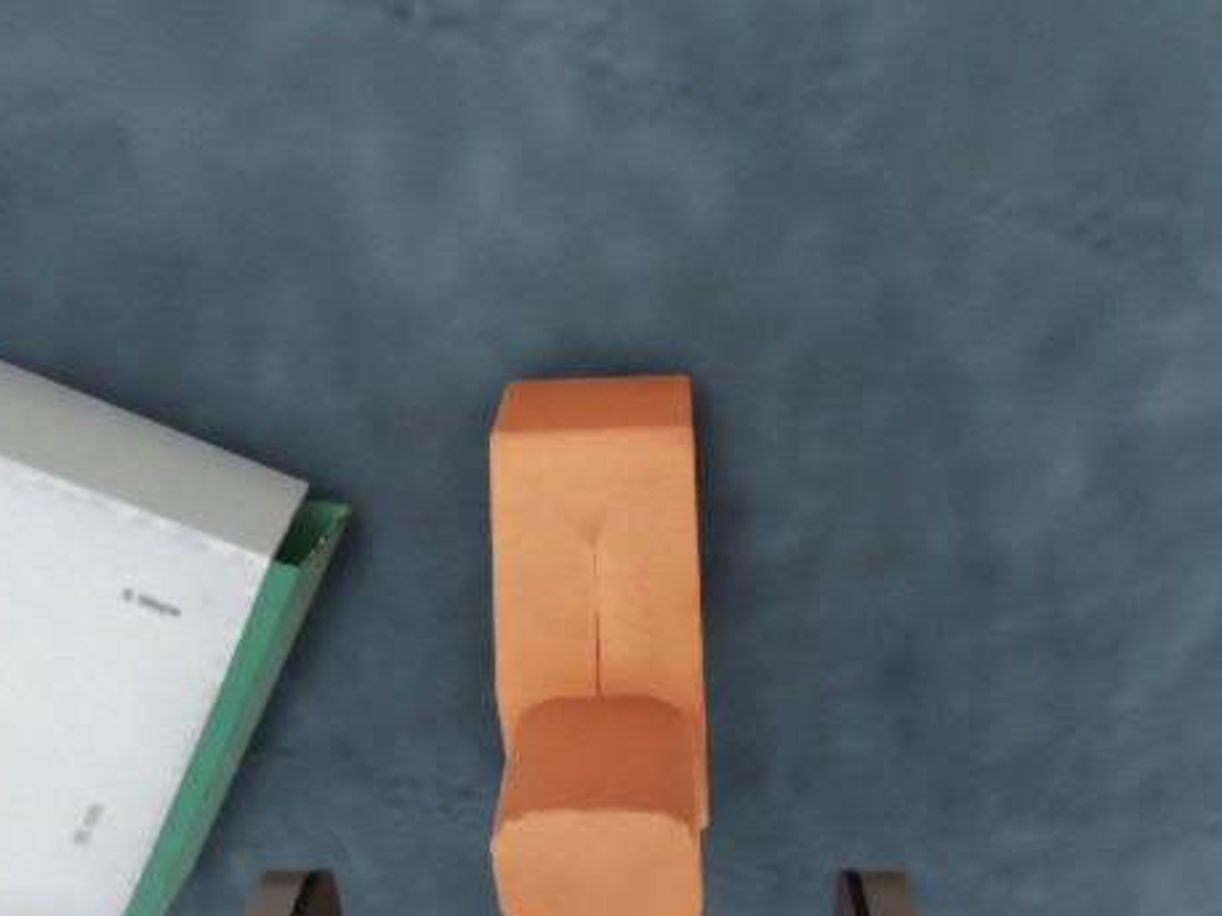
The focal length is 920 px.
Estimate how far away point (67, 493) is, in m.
0.140
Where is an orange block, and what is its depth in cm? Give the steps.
Position in the image: (589, 571)
Opposite edges: (495, 660), (702, 660)
Size in the image = 702 - 495 = 207 px
Physical size ≈ 3.1 cm
Depth = focal length × physical size / size in the image = 920 × 3.1 / 207 = 13.8 cm
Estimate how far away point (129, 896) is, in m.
0.180
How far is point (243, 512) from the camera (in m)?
0.151
